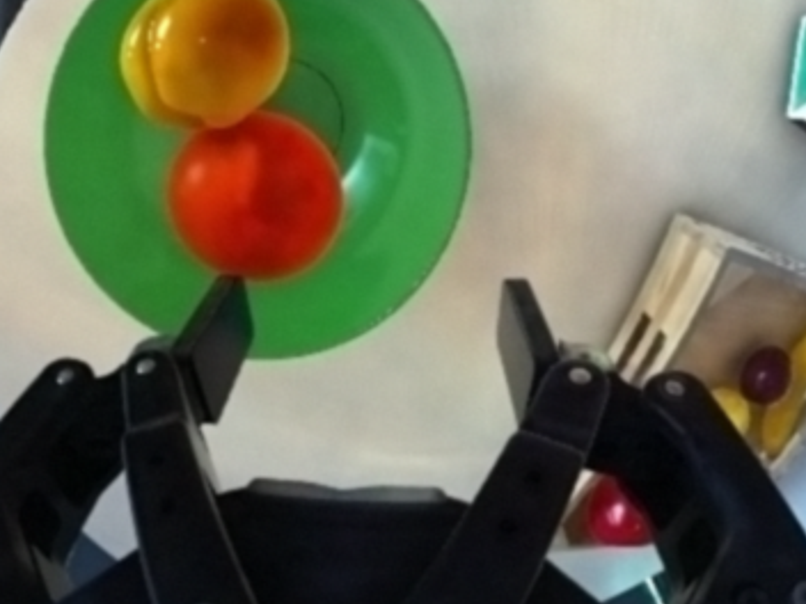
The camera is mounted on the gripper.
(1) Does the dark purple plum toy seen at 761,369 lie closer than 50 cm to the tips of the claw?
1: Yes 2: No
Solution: 1
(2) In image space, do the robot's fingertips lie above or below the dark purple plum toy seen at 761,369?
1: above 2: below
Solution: 1
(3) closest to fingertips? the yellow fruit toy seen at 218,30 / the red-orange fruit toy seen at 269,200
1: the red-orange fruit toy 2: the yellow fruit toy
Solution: 1
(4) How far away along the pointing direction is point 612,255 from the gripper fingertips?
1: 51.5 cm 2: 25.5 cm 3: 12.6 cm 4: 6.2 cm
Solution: 3
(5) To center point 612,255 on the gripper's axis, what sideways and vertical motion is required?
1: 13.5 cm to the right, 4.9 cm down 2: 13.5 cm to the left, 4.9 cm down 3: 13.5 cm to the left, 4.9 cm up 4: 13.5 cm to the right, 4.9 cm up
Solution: 1
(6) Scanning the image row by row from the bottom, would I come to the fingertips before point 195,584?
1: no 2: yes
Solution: 1
